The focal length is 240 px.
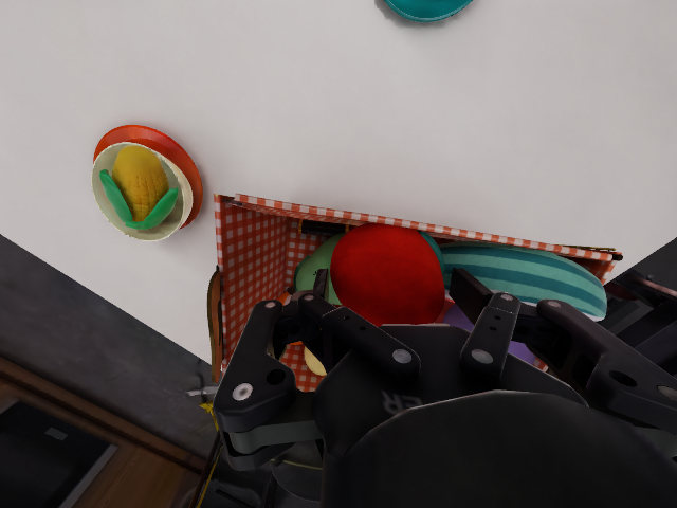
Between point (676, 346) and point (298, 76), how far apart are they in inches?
18.66

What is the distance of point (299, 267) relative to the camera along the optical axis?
0.759 ft

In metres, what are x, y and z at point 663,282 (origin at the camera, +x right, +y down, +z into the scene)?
(1.542, 0.133, 1.118)

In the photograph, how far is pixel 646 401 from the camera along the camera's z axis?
0.07 meters

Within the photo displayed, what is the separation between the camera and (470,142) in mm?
220

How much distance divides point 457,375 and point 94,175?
29.5 cm

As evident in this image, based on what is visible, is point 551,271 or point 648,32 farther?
point 648,32

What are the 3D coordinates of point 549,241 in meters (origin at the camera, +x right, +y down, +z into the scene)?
(0.227, -0.013, 0.253)

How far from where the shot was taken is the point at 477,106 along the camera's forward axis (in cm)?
21.0

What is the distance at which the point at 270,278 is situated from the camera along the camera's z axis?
0.754 feet

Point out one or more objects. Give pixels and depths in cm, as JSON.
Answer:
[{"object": "yellow toy corn", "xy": [135, 201], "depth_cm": 19.0}]

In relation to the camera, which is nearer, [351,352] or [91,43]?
[351,352]

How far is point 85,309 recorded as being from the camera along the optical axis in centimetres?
119.1

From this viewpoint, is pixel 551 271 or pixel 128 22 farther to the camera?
pixel 128 22

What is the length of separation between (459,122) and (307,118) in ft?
0.45

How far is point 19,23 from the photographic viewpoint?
193 millimetres

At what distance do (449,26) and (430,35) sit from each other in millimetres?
16

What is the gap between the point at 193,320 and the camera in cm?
29.5
